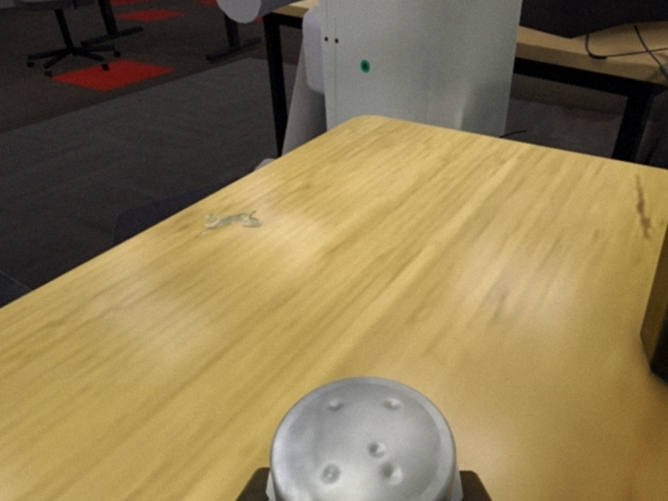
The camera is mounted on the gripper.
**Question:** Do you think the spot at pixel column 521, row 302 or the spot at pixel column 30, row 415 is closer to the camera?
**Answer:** spot at pixel column 30, row 415

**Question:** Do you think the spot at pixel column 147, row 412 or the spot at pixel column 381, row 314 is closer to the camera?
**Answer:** spot at pixel column 147, row 412

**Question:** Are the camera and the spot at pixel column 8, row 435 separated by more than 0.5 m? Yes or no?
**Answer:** No

